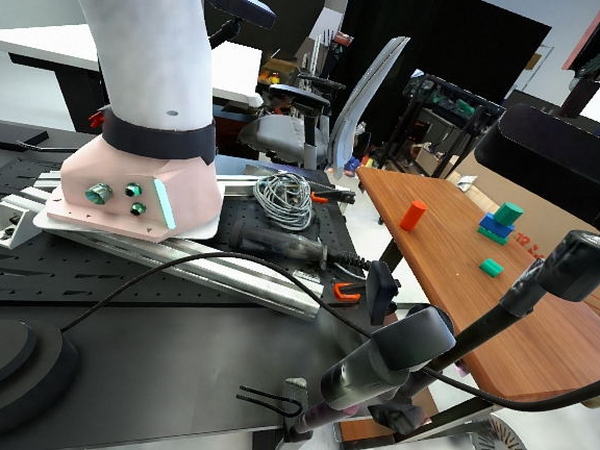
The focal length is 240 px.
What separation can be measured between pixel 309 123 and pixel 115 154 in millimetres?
872

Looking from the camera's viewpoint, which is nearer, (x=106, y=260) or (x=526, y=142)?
(x=526, y=142)

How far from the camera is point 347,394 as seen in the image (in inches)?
5.52

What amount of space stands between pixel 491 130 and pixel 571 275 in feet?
0.330

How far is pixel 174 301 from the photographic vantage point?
326 mm

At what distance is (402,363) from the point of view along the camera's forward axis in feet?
0.363

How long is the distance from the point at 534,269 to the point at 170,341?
36.2cm

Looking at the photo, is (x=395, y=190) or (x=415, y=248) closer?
(x=415, y=248)

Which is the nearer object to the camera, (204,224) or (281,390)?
(281,390)

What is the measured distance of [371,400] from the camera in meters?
0.297

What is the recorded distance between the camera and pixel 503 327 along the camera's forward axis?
17.9 cm

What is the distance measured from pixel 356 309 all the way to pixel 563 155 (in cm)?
31.4

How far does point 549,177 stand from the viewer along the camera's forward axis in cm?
14.9

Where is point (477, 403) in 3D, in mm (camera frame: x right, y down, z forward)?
(410, 410, 550)

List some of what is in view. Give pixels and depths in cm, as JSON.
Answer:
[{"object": "green block", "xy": [515, 211], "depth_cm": 51.7}, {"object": "brown board", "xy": [484, 201], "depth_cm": 70.0}, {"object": "grey chair", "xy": [314, 149], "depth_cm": 109.9}]

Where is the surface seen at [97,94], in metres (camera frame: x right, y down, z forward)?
(-0.610, -0.397, 0.756)

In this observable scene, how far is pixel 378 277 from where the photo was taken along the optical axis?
131 millimetres

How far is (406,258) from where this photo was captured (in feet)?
1.537
